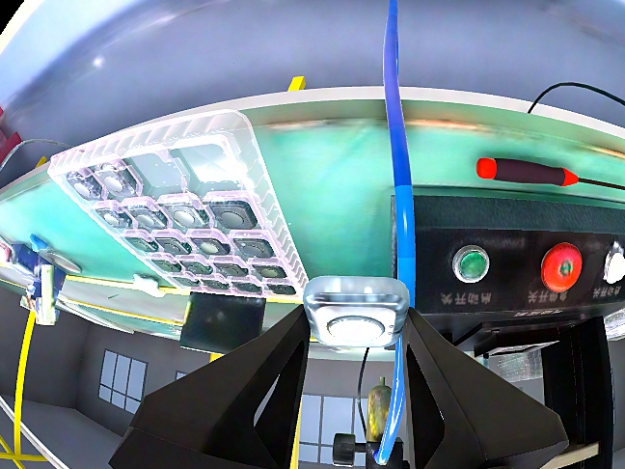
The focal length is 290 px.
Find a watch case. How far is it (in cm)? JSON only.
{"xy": [360, 300], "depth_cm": 9.4}
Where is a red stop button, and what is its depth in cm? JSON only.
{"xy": [560, 262], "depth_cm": 17.7}
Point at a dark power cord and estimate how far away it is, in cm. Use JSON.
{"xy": [584, 86], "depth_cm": 33.3}
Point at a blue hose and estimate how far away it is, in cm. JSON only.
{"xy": [401, 157], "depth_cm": 14.5}
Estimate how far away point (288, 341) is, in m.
0.083
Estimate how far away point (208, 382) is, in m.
0.051
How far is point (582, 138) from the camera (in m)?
0.152
